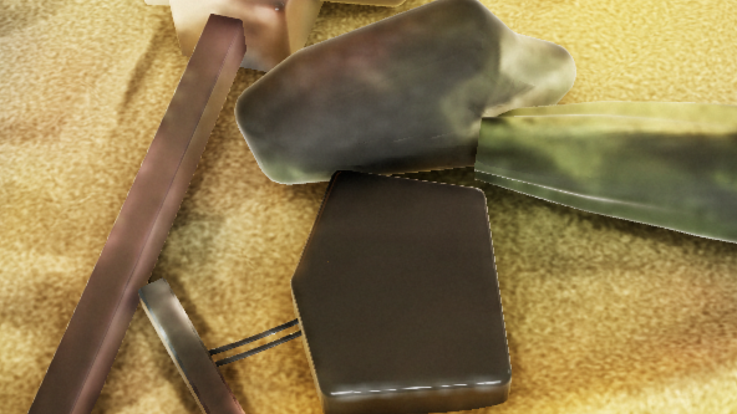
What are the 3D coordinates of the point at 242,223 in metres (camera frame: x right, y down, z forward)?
(-0.053, 0.007, 0.500)

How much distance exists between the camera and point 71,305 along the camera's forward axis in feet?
1.56

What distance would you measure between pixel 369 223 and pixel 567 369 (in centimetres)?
9.5

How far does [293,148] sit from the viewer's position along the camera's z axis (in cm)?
47.3

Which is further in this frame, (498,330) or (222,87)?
(222,87)

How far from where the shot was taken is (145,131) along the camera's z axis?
0.53 m

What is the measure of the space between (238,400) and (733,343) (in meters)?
0.19

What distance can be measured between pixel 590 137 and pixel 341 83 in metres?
0.10

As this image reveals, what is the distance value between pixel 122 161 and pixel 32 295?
0.08m

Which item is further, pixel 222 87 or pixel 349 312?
pixel 222 87

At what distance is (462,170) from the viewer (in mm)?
514

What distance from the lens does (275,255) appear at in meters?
0.49

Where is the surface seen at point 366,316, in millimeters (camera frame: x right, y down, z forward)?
(-1, 41, 442)

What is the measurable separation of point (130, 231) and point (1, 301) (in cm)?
6.1

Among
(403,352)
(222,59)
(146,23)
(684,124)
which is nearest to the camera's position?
(403,352)

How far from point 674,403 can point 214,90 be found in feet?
0.75

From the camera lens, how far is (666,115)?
1.547ft

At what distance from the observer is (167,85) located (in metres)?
0.55

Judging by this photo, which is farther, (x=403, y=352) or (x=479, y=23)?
(x=479, y=23)

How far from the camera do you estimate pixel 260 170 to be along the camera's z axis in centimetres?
51.7

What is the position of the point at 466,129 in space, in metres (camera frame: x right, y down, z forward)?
(0.040, -0.032, 0.488)

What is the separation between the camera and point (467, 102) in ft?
1.58

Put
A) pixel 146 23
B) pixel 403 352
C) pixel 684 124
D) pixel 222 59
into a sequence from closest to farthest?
1. pixel 403 352
2. pixel 684 124
3. pixel 222 59
4. pixel 146 23
